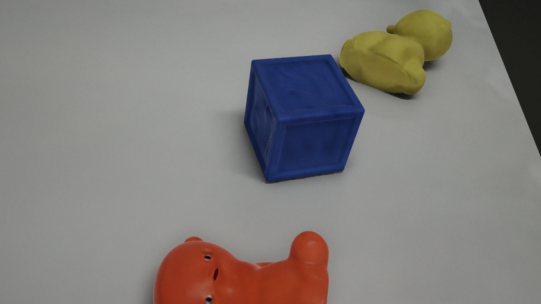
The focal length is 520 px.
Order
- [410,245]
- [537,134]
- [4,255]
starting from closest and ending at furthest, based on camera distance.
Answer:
[4,255] → [410,245] → [537,134]

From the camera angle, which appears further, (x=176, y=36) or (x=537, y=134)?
(x=537, y=134)

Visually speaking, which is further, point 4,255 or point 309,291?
point 4,255

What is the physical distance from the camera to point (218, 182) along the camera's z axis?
31.6cm

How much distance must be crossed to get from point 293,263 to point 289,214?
69 mm

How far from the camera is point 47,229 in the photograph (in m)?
0.280

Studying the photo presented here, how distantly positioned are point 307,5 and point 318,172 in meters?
0.200

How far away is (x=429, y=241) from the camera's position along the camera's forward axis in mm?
305

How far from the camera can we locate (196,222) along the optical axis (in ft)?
0.966

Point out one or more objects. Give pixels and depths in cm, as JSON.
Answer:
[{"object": "yellow toy", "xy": [426, 37], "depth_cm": 39.6}, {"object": "blue block", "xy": [298, 132], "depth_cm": 29.4}]

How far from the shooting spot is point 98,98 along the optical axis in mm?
352

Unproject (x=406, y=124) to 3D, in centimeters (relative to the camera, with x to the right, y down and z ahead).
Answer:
(9.8, -2.0, 37.3)

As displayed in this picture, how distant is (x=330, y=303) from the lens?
10.67 inches

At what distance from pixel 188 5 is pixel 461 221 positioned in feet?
0.922

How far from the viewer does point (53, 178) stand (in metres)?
0.303

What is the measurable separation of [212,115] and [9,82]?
14.0 centimetres

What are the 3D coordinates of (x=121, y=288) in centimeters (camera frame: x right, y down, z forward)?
(-7.6, 7.0, 26.2)

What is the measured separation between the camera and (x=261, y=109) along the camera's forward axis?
312 millimetres
